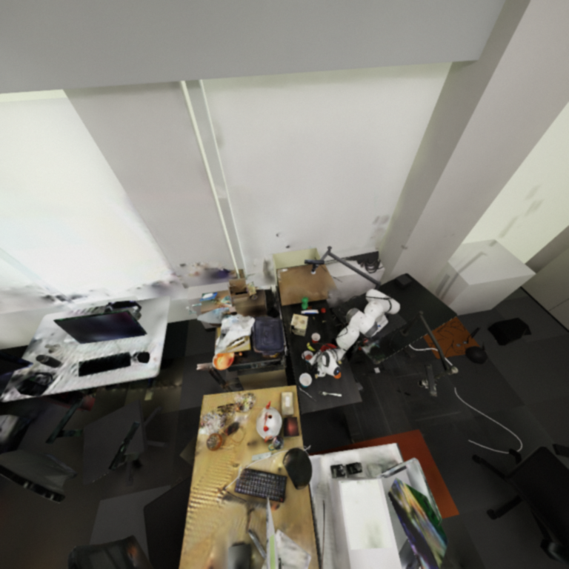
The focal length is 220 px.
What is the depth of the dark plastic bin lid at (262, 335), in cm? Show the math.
Physical span ≈ 27.2 cm
Opposite edges: (252, 336), (282, 334)
Span in pixels = √((282 - 252)² + (336 - 334)²) = 30 px
Depth = focal length × physical span / span in pixels = 220 × 27.2 / 30 = 199.5 cm
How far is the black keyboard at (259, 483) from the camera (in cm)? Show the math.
Physical span ≈ 32.1 cm
Opposite edges: (237, 479), (285, 489)
Span in pixels = √((285 - 237)² + (489 - 479)²) = 49 px
Depth = focal length × physical span / span in pixels = 220 × 32.1 / 49 = 144.1 cm
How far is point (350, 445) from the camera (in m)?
2.179
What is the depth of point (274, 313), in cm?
219.2
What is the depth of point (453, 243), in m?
2.300
